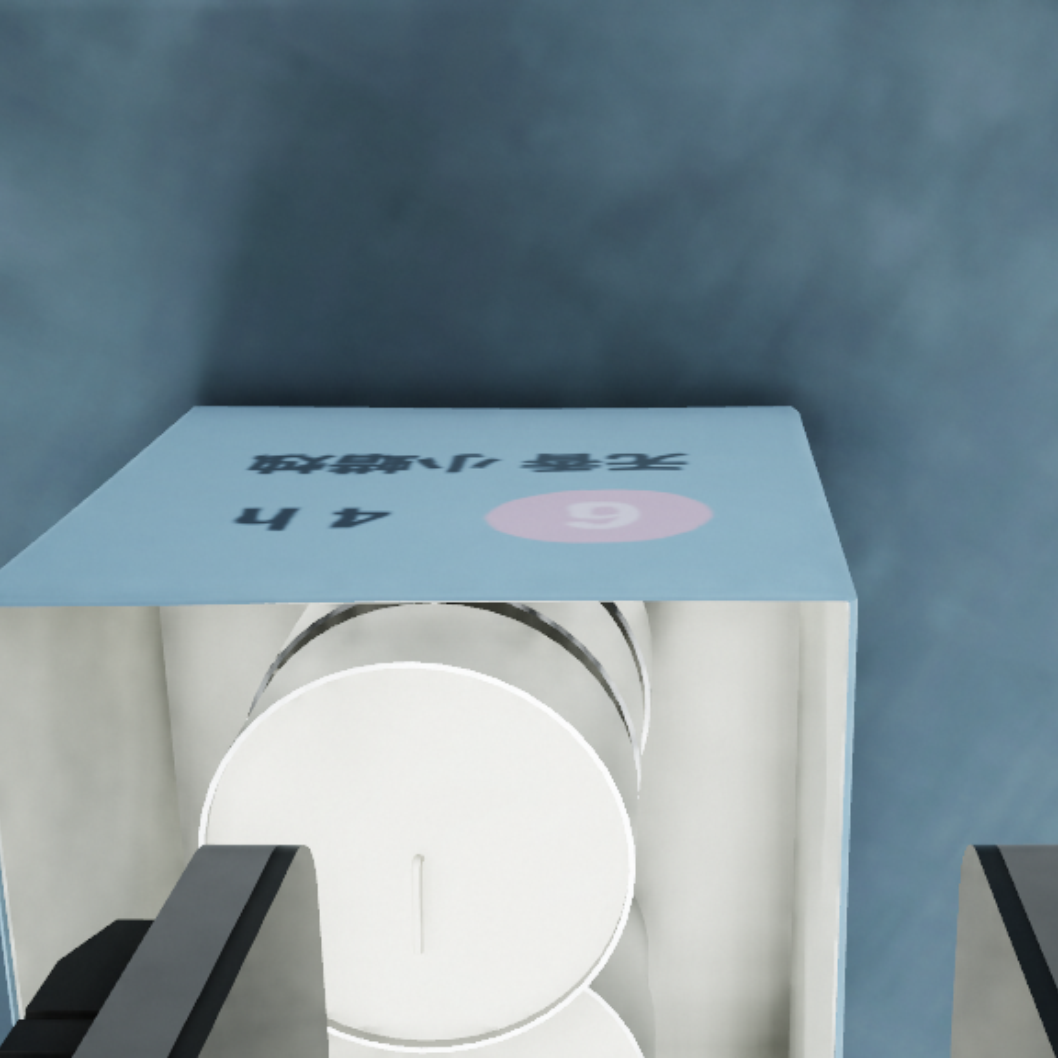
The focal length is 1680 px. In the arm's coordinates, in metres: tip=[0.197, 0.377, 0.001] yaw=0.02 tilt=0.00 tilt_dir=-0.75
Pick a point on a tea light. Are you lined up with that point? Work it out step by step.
Tea light: at (526, 770)
Where the gripper would land: (652, 602)
Offset right in the picture: about -0.010 m
Offset up in the picture: about 0.000 m
Picture right, in the arm's axes = (cos(yaw), sin(yaw)) = (cos(0.02), sin(0.02)) = (1.000, 0.020)
Picture up, in the arm's axes = (-sin(yaw), cos(yaw)) = (-0.020, 1.000)
Move = offset right * picture right + offset up * picture up = -0.010 * (1.000, 0.020) + 0.000 * (-0.020, 1.000) = (-0.010, 0.000) m
Target = tip + move = (0.197, 0.377) + (-0.010, 0.000) = (0.187, 0.377) m
Distance to move = sqrt((-0.010)^2 + 0.000^2) = 0.010 m
Lined up (within 0.02 m)? 0.010 < 0.02, so yes
